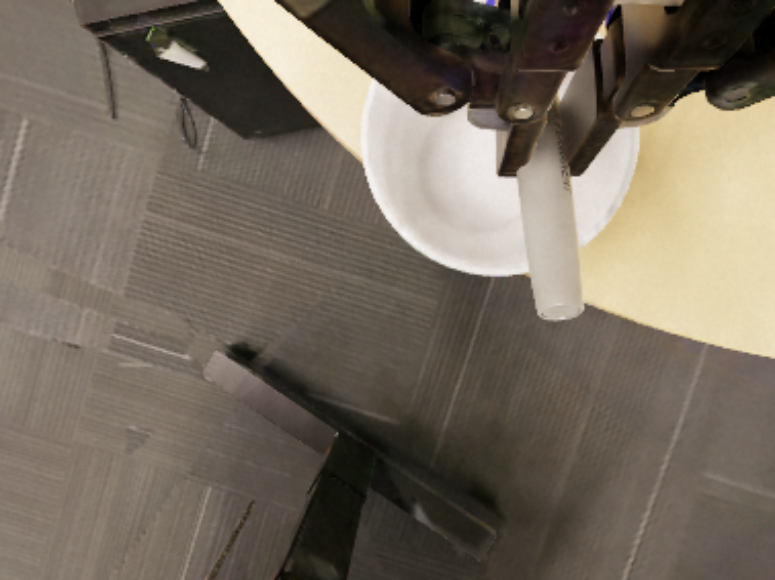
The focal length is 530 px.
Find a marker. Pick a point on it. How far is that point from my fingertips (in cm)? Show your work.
Where the fingertips would meet: pixel (536, 146), depth ≈ 16.6 cm
Marker: pixel (554, 261), depth ≈ 13.9 cm
Forward = object depth - fingertip depth = 13.9 - 16.6 = -2.7 cm
Right of the fingertips ≈ -0.2 cm
Down from the fingertips ≈ 3.8 cm
Total distance = sqrt(forward^2 + right^2 + down^2) = sqrt((-2.7)^2 + (-0.2)^2 + 3.8^2) = 4.7 cm
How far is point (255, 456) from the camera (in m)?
1.071
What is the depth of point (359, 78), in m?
0.313
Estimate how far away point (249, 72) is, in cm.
72.1
